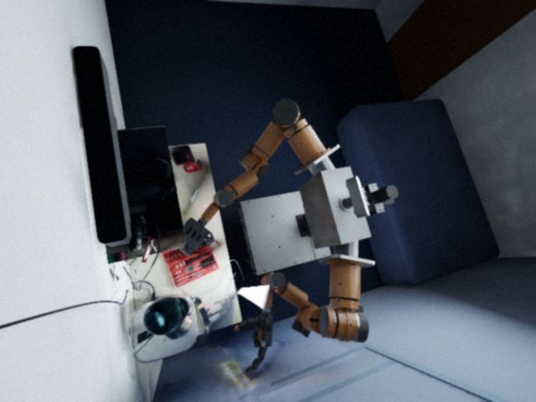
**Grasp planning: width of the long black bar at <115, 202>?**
12.9 centimetres.

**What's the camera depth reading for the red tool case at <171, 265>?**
147.4 centimetres.

